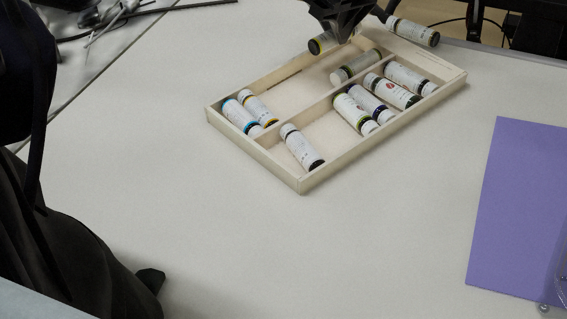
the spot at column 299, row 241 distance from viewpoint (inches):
27
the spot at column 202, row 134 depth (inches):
33
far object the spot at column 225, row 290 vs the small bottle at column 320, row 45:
small bottle at column 320, row 45
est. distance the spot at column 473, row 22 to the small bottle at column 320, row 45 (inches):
10
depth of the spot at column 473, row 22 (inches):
38
